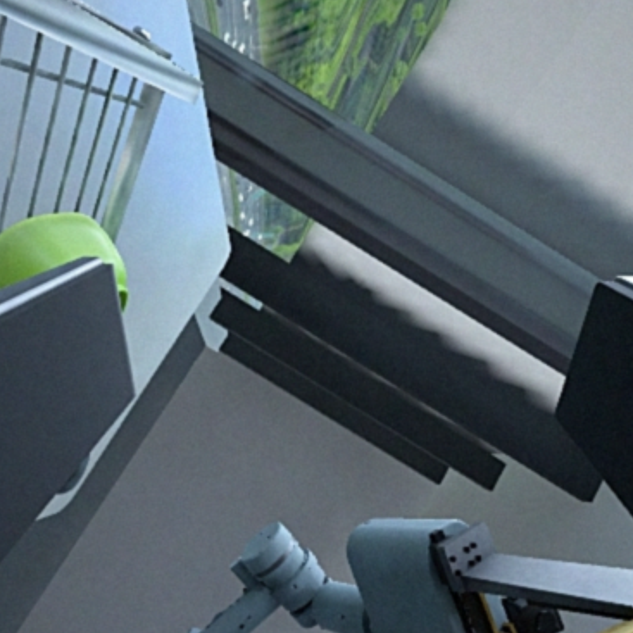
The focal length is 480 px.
Question: Okay, the point at x=171, y=297 versus the point at x=92, y=97: which one's closer to the camera?
Answer: the point at x=92, y=97

Question: What depth would a depth sensor at the camera report for the point at x=90, y=411? No need to be exact.
Answer: 0.08 m

Question: How far does the camera sit from the point at x=64, y=90? No need to be exact.
Answer: 0.44 m

Question: Compute the depth of the point at x=252, y=573 in camera coordinates. No need to be exact.
Answer: 0.40 m

Question: i need the depth for the point at x=59, y=259
No need to be exact.
Answer: 0.22 m

Question: Please report the distance between the lens and the point at x=50, y=433. No need to be exact.
Answer: 0.07 m

Question: how far away is the point at x=90, y=411 from the point at x=64, y=90
No need to be exact.
Answer: 0.45 m

